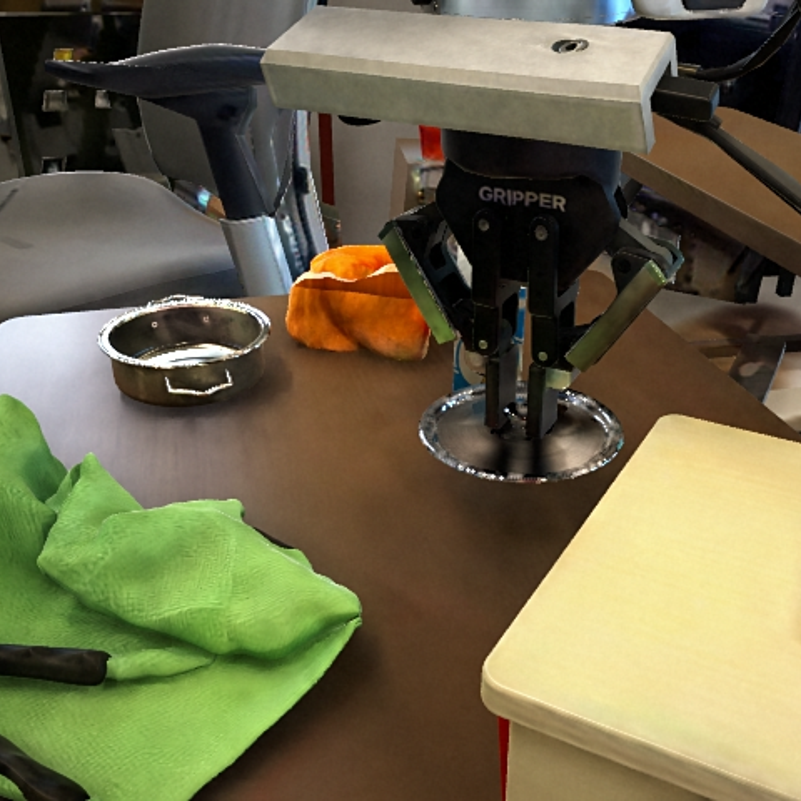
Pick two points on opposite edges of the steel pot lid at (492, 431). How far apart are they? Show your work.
Physical size ≈ 9.6 cm
Edges: (419, 431), (622, 431)
Apparent size = 622 - 419 = 203 px
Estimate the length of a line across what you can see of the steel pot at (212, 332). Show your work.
Physical size ≈ 9.0 cm
Edges: (102, 351), (263, 351)
Apparent size = 263 - 102 = 161 px
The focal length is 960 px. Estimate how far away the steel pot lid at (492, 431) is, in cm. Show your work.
Depth = focal length · physical size / apparent size = 960 · 9.6 / 203 = 45.4 cm
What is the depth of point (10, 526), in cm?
39.6
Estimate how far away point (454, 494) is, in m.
0.482
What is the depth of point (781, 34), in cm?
32.4
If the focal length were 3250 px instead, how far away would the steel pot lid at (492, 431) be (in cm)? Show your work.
Depth = focal length · physical size / apparent size = 3250 · 9.6 / 203 = 153.7 cm
